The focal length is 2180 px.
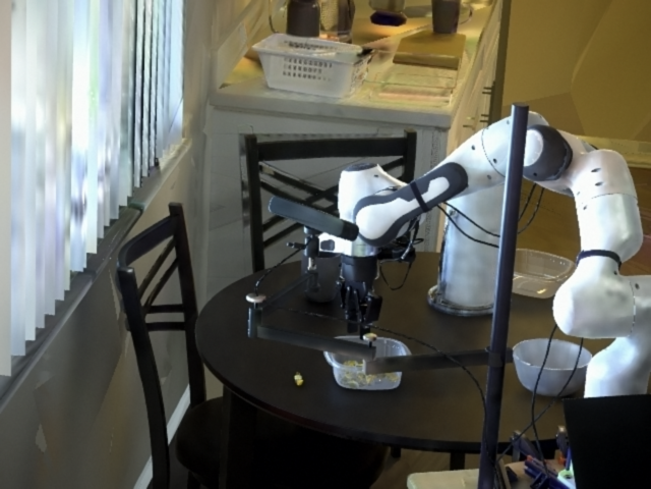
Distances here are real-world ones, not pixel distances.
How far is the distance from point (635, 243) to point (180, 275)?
142.3 cm

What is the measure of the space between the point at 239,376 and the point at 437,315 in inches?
22.44

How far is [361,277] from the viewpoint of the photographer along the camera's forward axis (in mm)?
4353

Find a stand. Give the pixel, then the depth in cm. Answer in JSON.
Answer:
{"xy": [478, 311], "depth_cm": 479.7}

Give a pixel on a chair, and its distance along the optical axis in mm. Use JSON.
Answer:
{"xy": [203, 464], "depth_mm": 4720}

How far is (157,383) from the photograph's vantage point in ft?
15.302

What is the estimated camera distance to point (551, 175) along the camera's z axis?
396.9 cm

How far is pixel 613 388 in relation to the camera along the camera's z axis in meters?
3.882

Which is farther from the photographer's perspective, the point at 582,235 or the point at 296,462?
the point at 296,462

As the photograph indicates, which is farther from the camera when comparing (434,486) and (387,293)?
(387,293)

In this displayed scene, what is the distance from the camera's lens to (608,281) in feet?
12.599

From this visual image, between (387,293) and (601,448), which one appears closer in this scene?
(601,448)

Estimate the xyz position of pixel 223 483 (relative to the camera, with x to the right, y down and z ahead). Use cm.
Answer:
(-21.6, 50.3, 460.3)

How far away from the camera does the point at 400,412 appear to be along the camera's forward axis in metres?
4.301

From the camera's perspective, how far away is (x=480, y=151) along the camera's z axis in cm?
412.3

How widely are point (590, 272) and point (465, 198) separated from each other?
924mm

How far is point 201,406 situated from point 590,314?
1405mm

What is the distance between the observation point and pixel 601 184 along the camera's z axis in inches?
154.41

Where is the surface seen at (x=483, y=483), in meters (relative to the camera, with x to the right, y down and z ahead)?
(0.267, 0.403, 3.688)
